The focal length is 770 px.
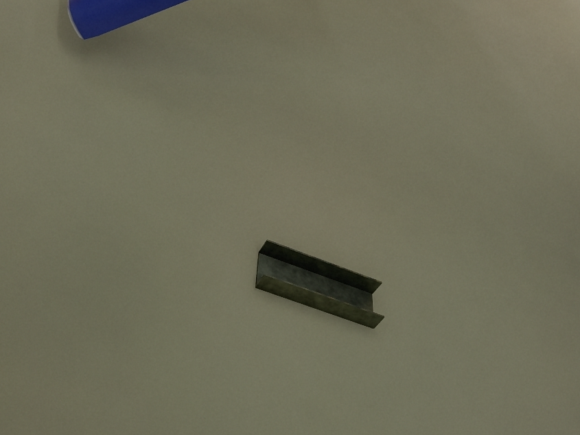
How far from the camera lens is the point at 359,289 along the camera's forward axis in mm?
206

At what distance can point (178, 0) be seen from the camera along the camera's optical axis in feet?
0.666

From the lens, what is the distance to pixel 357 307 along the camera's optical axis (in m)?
0.194

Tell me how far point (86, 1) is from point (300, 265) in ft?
0.294

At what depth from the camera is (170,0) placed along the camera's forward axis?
203 mm

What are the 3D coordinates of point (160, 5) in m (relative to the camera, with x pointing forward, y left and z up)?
(0.203, 0.034, 0.056)

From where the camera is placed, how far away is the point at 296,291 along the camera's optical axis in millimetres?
190

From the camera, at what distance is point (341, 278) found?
0.667 ft

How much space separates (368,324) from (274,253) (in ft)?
0.100

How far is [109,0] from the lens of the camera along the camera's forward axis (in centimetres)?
20.2

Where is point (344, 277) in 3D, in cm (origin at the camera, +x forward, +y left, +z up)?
(20.3, -1.4, -1.6)

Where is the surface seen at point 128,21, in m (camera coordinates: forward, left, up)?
(0.205, 0.043, 0.052)

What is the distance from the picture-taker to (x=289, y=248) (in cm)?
19.6

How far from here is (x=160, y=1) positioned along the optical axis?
0.202m

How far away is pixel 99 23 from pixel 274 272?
81 millimetres

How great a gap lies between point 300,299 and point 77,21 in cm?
9.4

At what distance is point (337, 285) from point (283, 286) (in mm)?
20
